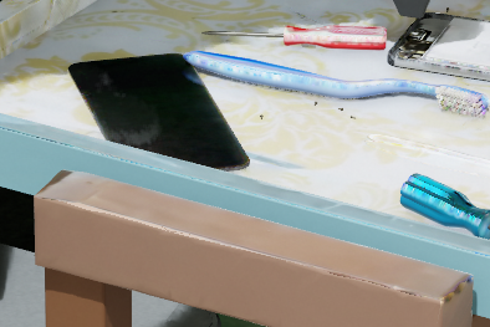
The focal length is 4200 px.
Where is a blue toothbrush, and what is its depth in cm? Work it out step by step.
Location: (272, 77)
Opposite edges: (190, 63), (488, 104)
Apparent size = sqrt((488 - 190)**2 + (104 - 63)**2) = 301 px
True size ~ 18.3 cm
Distance from the camera = focal length * true size / apparent size = 4200 * 18.3 / 301 = 255.3 cm
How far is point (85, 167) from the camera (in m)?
2.34
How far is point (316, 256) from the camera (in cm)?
224.7
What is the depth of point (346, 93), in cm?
245.9
